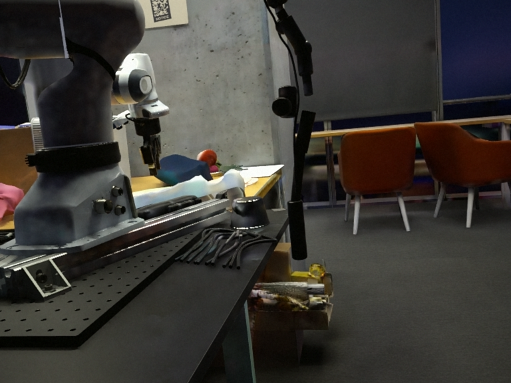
Prompt: Measured side to side, is the glossy black tapered cylinder larger than 53 mm?
Response: Yes

Prompt: how far away is the glossy black tapered cylinder from the camera in this shot
(in mm) Leave out the unit.
Response: 907

